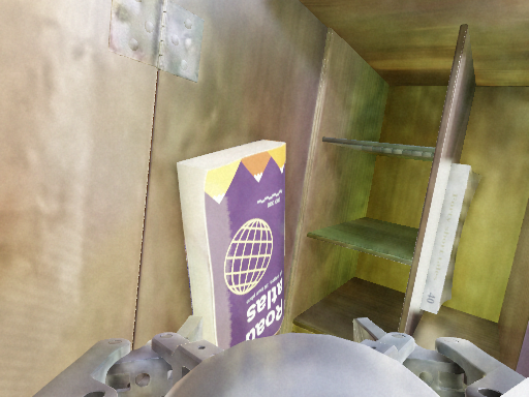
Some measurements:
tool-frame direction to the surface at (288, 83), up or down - up
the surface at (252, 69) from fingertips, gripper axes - left 0.018 m, then up 0.190 m, then forward 0.073 m
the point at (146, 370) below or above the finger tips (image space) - below
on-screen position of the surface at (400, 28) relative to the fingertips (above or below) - above
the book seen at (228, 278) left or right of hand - left
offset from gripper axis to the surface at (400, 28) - right 0.135 m, then up 0.266 m
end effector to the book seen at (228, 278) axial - 0.064 m
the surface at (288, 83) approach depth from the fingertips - 0.122 m
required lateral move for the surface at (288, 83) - right
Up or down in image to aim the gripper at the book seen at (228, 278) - up
